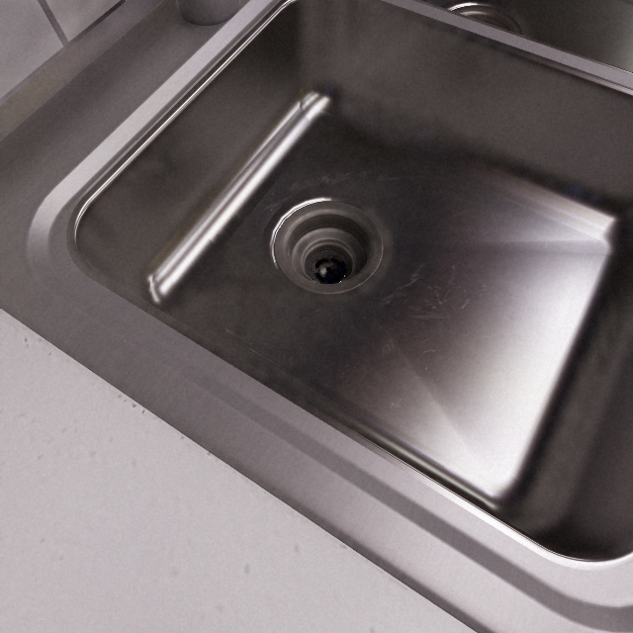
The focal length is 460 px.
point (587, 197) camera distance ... 45.7 cm
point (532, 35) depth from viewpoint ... 58.7 cm
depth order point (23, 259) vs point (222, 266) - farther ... point (222, 266)
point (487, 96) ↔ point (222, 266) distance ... 30.5 cm
